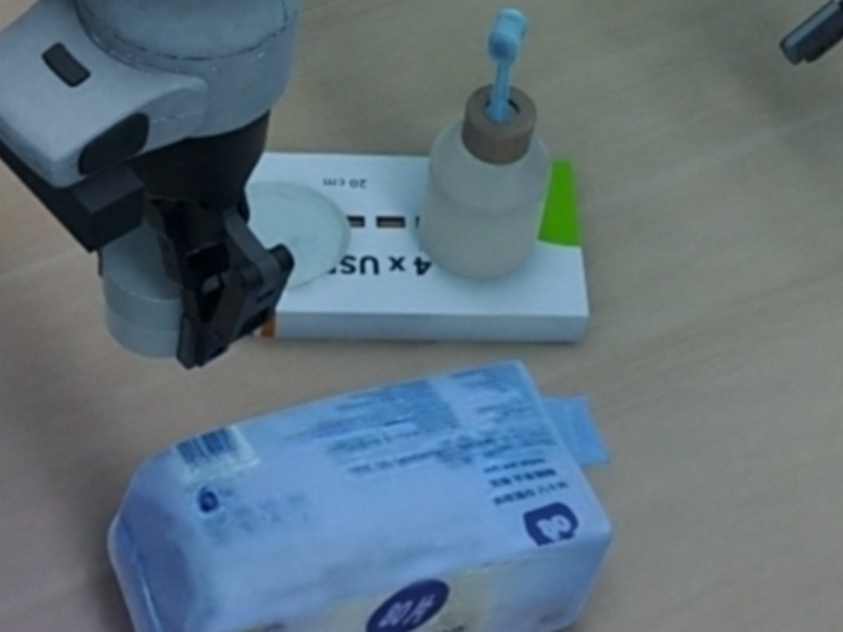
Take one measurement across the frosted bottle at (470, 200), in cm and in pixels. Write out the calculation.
Physical size ≈ 6.4 cm
Edge pixels: (423, 191), (541, 214)
Size in the image = √((541 − 423)² + (214 − 191)²) = 120 px
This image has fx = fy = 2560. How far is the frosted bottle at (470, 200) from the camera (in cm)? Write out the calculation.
Distance = focal length × physical size ÷ size in the image = 2560 × 6.4 ÷ 120 = 136.5 cm
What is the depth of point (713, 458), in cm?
136.4
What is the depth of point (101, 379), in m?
1.335
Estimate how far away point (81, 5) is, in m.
0.986
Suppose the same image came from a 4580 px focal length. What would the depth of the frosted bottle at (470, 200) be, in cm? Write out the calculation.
Distance = focal length × physical size ÷ size in the image = 4580 × 6.4 ÷ 120 = 244.3 cm
